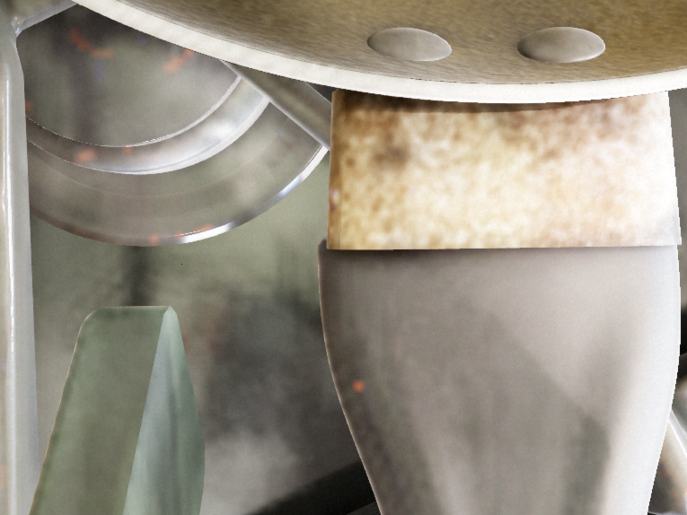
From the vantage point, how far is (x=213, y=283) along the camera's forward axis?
207 mm

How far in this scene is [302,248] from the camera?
0.207 m

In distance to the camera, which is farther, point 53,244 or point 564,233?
point 53,244

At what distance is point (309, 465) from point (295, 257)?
0.131 ft

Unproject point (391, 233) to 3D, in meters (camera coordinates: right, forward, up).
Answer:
(0.005, 0.114, 0.003)

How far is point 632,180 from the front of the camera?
11.6 centimetres

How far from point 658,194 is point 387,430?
3.9 cm

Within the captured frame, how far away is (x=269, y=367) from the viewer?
20.8 centimetres

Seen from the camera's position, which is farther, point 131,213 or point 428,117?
point 131,213

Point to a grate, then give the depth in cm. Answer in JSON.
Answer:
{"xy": [6, 206], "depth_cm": 15.3}

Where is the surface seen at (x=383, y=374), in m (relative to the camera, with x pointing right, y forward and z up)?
(0.004, 0.113, -0.012)

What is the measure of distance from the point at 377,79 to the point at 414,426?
0.036 metres

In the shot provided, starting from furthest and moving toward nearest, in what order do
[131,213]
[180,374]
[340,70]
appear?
[131,213] > [340,70] > [180,374]

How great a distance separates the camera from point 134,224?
0.205 meters

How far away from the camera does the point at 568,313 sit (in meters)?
0.114

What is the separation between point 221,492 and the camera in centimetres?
20.9

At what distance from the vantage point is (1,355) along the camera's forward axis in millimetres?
153
